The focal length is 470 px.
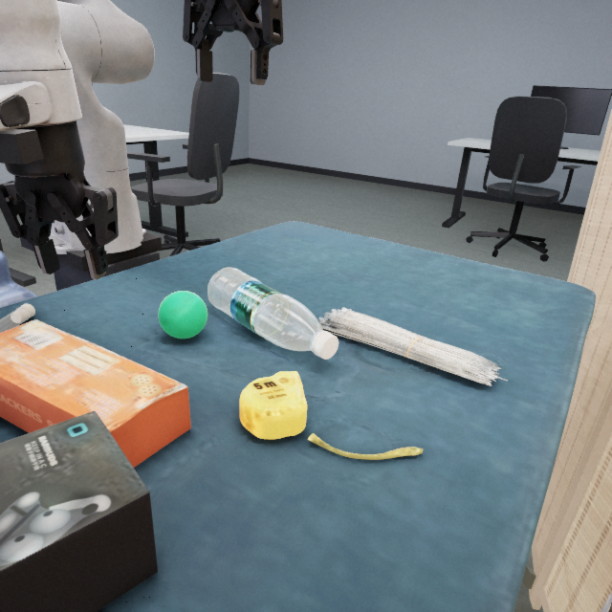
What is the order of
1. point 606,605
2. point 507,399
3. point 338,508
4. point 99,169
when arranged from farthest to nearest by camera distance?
1. point 99,169
2. point 507,399
3. point 338,508
4. point 606,605

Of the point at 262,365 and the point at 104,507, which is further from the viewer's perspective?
the point at 262,365

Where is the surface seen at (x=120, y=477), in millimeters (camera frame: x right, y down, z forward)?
(-119, 109, 298)

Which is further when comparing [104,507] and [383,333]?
[383,333]

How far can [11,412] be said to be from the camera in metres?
0.438

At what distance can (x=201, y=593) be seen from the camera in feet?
1.014

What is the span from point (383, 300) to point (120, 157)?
20.42 inches

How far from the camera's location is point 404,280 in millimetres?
861

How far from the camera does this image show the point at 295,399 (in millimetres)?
450

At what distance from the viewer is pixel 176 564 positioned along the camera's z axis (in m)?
0.326

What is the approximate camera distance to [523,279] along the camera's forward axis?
0.905 meters

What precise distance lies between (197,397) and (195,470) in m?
0.108

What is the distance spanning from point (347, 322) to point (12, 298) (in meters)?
0.594

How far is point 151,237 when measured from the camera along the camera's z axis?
0.924 m

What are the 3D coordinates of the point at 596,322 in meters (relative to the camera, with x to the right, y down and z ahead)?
(0.631, 0.036, 1.017)

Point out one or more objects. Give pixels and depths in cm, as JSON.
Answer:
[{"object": "yellow tape measure", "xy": [275, 404], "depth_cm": 44.1}, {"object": "green ball", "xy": [180, 319], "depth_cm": 58.2}, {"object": "clear water bottle", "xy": [280, 318], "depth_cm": 57.2}]

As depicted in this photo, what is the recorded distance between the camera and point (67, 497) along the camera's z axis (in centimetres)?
28.2
